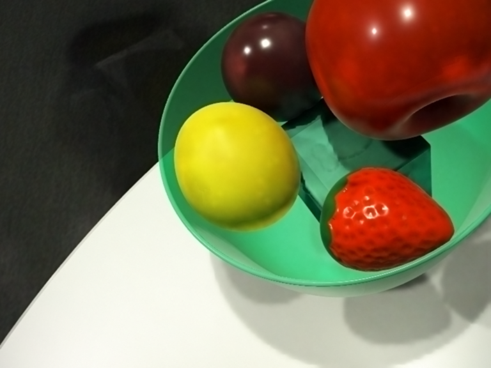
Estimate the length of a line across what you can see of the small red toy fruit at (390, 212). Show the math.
Real size ≈ 4.2 cm
Endpoints: (324, 245), (427, 194)
Size in the image = √((427 - 324)² + (245 - 194)²) = 115 px
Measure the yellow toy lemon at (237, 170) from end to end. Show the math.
Real size ≈ 5.3 cm
Endpoints: (237, 103), (237, 231)
Size in the image = 231 - 103 = 128 px
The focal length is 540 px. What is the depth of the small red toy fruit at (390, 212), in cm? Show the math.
Depth = focal length × real size / size in the image = 540 × 4.2 / 115 = 19.7 cm
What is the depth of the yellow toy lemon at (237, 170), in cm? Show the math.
Depth = focal length × real size / size in the image = 540 × 5.3 / 128 = 22.4 cm
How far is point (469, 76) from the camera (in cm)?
18.3
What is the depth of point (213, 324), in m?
0.280
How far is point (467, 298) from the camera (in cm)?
25.2
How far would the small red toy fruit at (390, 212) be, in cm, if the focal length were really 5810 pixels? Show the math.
Depth = focal length × real size / size in the image = 5810 × 4.2 / 115 = 212.2 cm
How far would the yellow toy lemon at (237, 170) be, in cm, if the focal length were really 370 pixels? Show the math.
Depth = focal length × real size / size in the image = 370 × 5.3 / 128 = 15.3 cm
